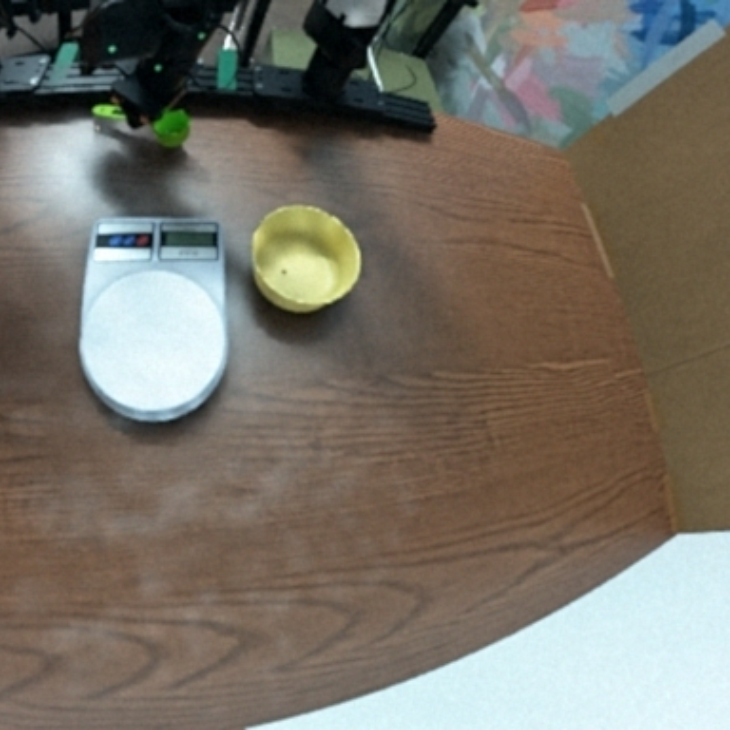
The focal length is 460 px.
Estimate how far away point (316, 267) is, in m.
0.521
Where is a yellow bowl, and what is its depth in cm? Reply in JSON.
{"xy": [318, 280], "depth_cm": 51.7}
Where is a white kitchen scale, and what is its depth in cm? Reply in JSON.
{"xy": [126, 348], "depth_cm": 36.9}
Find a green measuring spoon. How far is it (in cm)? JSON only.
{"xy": [172, 128], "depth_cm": 46.7}
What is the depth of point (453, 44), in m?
1.208
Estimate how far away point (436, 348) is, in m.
0.569
